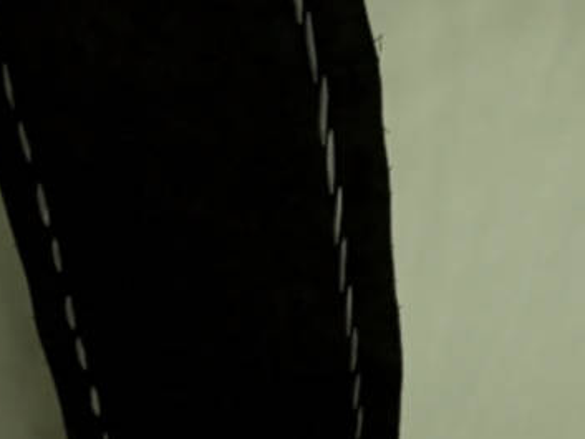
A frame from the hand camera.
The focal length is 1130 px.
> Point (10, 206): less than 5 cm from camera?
No.
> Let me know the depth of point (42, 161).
Depth: 9.4 cm.
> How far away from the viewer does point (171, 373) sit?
10.6 cm or so.
